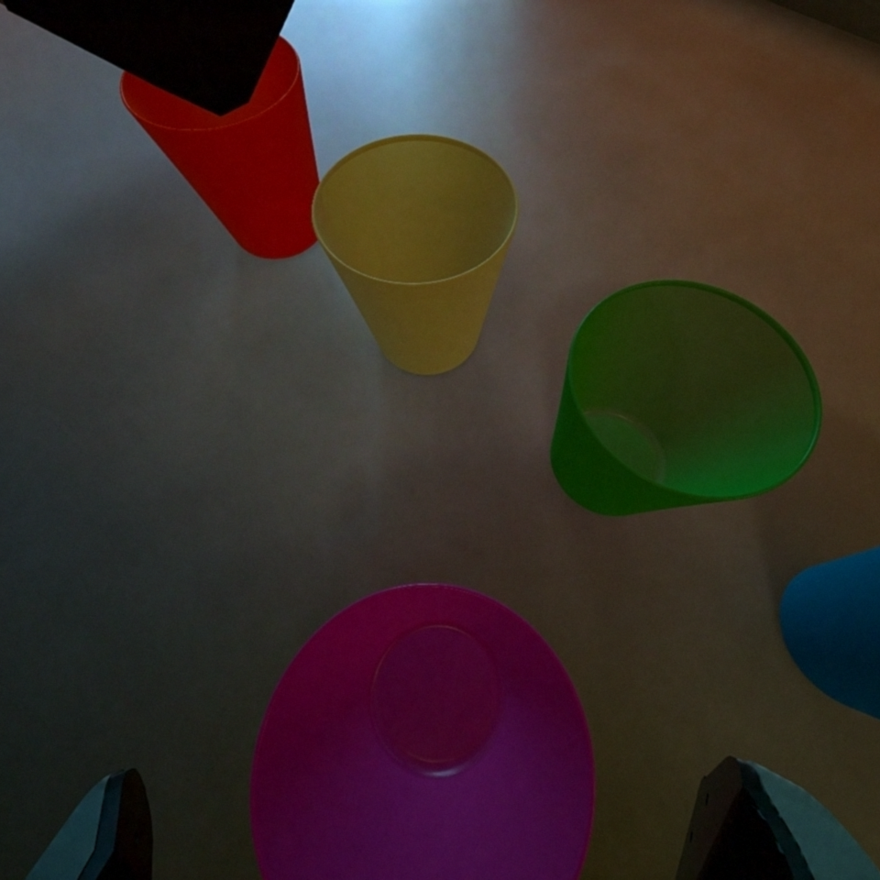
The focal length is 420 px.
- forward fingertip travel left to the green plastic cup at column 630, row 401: 14 cm
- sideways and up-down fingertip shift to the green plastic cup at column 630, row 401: 9 cm right / 3 cm up
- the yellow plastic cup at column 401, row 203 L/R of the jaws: Left
